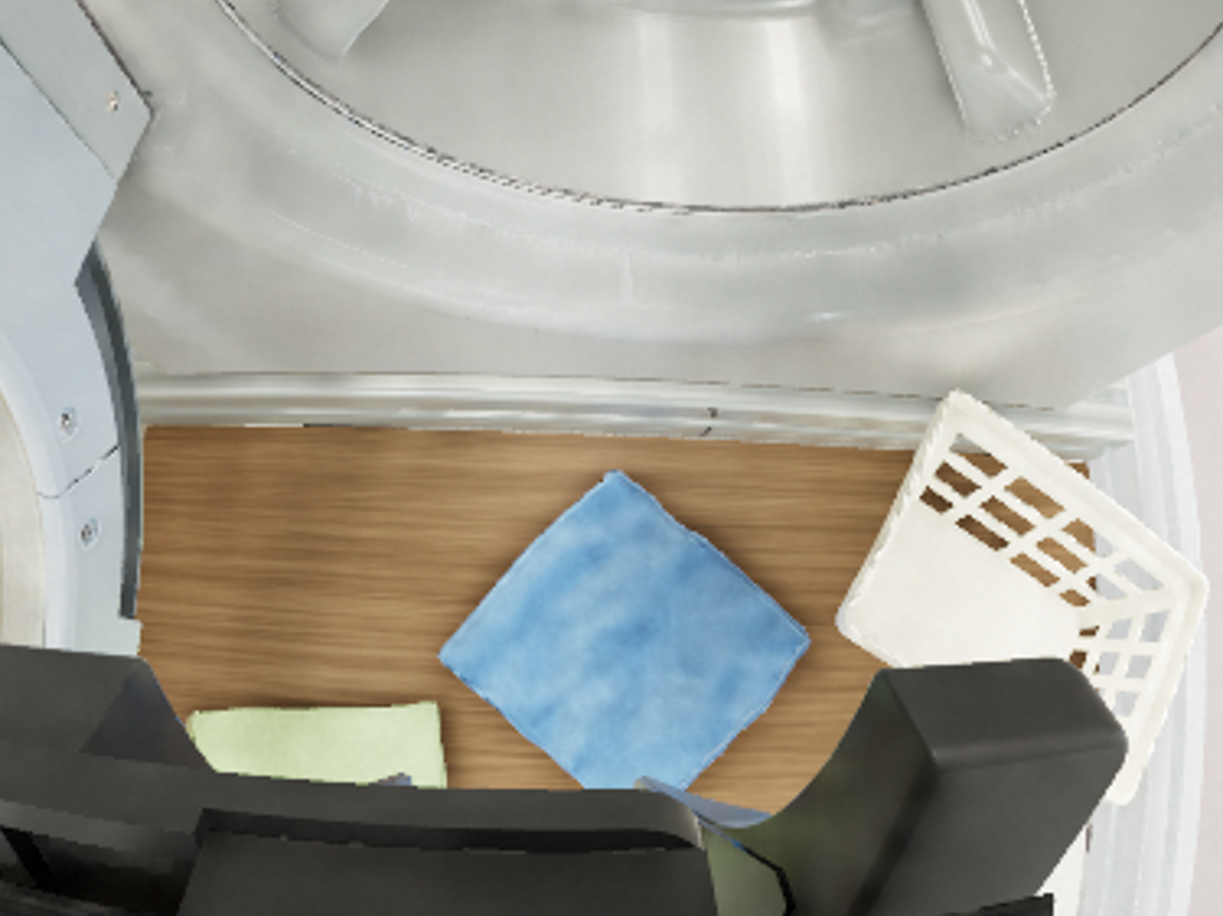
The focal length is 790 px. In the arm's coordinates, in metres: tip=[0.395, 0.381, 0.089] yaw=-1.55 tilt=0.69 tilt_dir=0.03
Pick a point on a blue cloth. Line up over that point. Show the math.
Blue cloth: at (591, 617)
Where the gripper would land: (530, 731)
Error right in the picture ≈ 0.023 m
Error up in the picture ≈ 0.044 m
Picture right, in the arm's axes = (cos(yaw), sin(yaw)) = (cos(-1.55), sin(-1.55)) = (0.021, -1.000)
Picture up, in the arm's axes = (-sin(yaw), cos(yaw)) = (1.000, 0.021)
Move = error right * picture right + error up * picture up = 0.023 * (0.021, -1.000) + 0.044 * (1.000, 0.021) = (0.044, -0.022) m
New position = tip + move = (0.395, 0.381) + (0.044, -0.022) = (0.439, 0.359) m
Length of the move = sqrt(0.044^2 + (-0.022)^2) = 0.049 m
Lined up before moving (within 0.02 m)? 0.049 >= 0.02, so no
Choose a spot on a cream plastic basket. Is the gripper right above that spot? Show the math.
Cream plastic basket: at (960, 581)
Where the gripper would land: (530, 731)
Error right in the picture ≈ 0.182 m
Error up in the picture ≈ 0.056 m
Picture right, in the arm's axes = (cos(yaw), sin(yaw)) = (cos(-1.55), sin(-1.55)) = (0.021, -1.000)
Picture up, in the arm's axes = (-sin(yaw), cos(yaw)) = (1.000, 0.021)
Move = error right * picture right + error up * picture up = 0.182 * (0.021, -1.000) + 0.056 * (1.000, 0.021) = (0.060, -0.181) m
New position = tip + move = (0.395, 0.381) + (0.060, -0.181) = (0.455, 0.200) m
Length of the move = sqrt(0.060^2 + (-0.181)^2) = 0.191 m
Lined up (within 0.02 m)? 0.191 >= 0.02, so no
